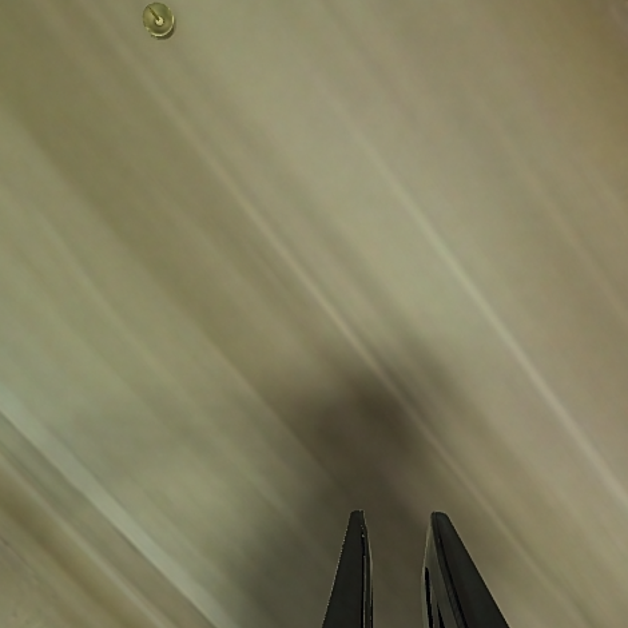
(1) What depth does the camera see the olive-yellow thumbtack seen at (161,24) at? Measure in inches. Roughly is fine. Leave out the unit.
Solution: 6
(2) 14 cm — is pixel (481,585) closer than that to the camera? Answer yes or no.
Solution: Yes
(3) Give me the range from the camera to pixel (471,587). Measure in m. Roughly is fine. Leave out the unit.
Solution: 0.08
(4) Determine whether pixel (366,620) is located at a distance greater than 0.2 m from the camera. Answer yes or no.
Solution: No
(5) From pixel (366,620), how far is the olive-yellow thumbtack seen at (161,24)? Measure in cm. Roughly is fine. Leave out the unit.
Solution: 18
